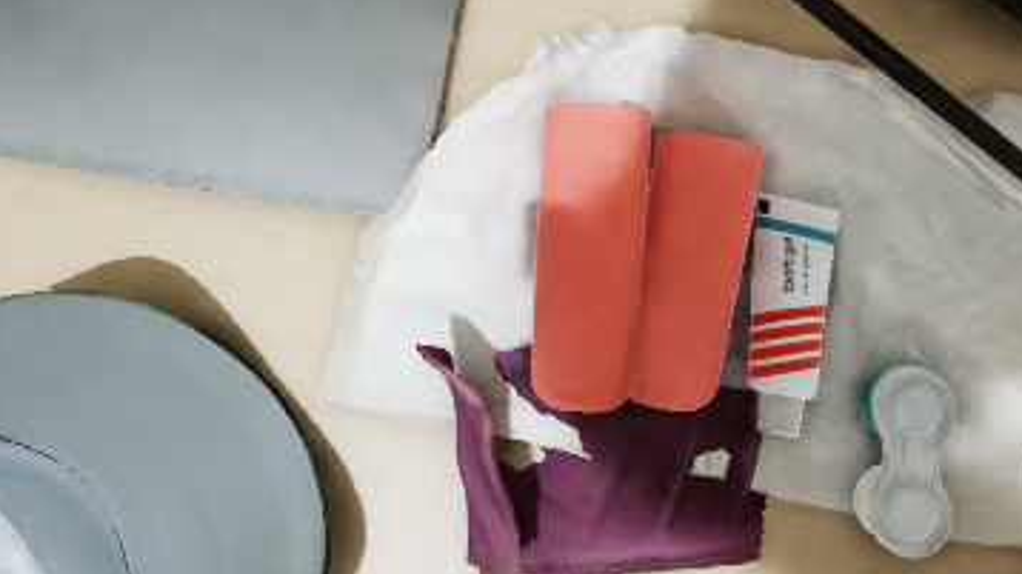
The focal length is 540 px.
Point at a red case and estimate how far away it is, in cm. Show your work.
Pixel: (600, 241)
Opposite edges: (578, 410), (599, 103)
Size in the image = √((599 − 578)² + (410 − 103)²) = 308 px
True size ≈ 11.2 cm
Depth = focal length × true size ÷ size in the image = 540 × 11.2 ÷ 308 = 19.6 cm
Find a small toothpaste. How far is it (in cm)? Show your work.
Pixel: (789, 326)
Opposite edges: (751, 291), (827, 301)
Size in the image = √((827 − 751)² + (301 − 291)²) = 77 px
True size ≈ 2.8 cm
Depth = focal length × true size ÷ size in the image = 540 × 2.8 ÷ 77 = 19.6 cm
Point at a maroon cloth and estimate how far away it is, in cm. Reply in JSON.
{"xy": [598, 509], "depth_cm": 19.9}
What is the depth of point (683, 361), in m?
0.192
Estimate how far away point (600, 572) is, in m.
0.194
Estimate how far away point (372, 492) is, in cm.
20.5
